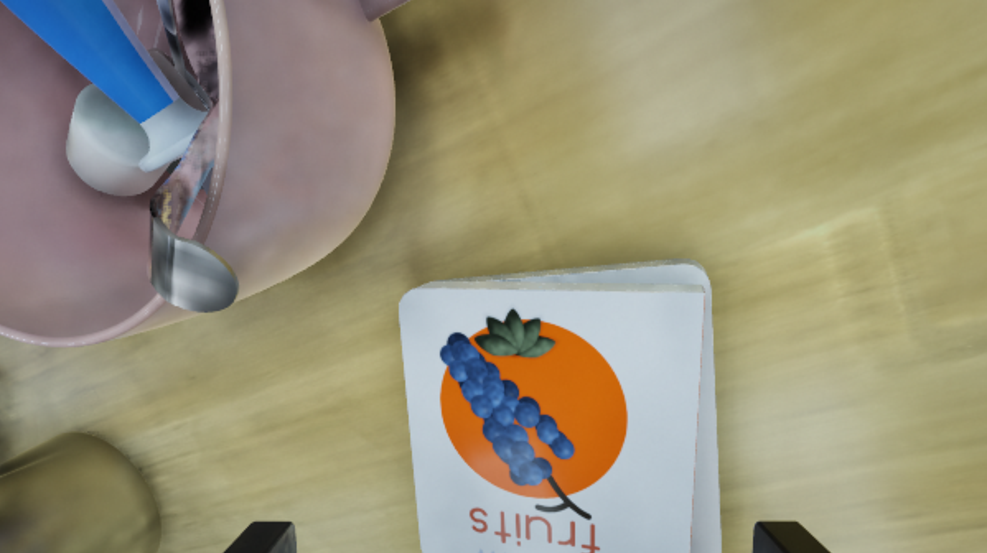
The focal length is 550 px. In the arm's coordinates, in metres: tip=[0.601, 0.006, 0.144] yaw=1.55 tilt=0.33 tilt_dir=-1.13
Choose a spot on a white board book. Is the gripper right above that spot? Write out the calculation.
White board book: pixel (509, 400)
Going straight down, the gripper lands at: (571, 423)
Error right in the image ~ -0.019 m
Error up in the image ~ 0.006 m
Image right, in the arm's axes = (cos(yaw), sin(yaw)) = (cos(1.55), sin(1.55)) = (0.021, 1.000)
Image up, in the arm's axes = (-sin(yaw), cos(yaw)) = (-1.000, 0.021)
Move = error right * image right + error up * image up = -0.019 * (0.021, 1.000) + 0.006 * (-1.000, 0.021) = (-0.006, -0.019) m
Target = tip + move = (0.601, 0.006) + (-0.006, -0.019) = (0.595, -0.013) m
Distance to move = sqrt((-0.006)**2 + (-0.019)**2) = 0.01992 m
Lined up (within 0.02 m)? 0.01992 < 0.02, so yes
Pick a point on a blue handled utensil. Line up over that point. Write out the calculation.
Blue handled utensil: pixel (112, 63)
Going straight down, the gripper lands at: (571, 423)
Error right in the image ~ -0.115 m
Error up in the image ~ 0.100 m
Image right, in the arm's axes = (cos(yaw), sin(yaw)) = (cos(1.55), sin(1.55)) = (0.021, 1.000)
Image up, in the arm's axes = (-sin(yaw), cos(yaw)) = (-1.000, 0.021)
Move = error right * image right + error up * image up = -0.115 * (0.021, 1.000) + 0.100 * (-1.000, 0.021) = (-0.102, -0.113) m
Target = tip + move = (0.601, 0.006) + (-0.102, -0.113) = (0.499, -0.107) m
Distance to move = sqrt((-0.102)**2 + (-0.113)**2) = 0.152 m
Lined up already (within 0.02 m)? 0.152 >= 0.02, so no
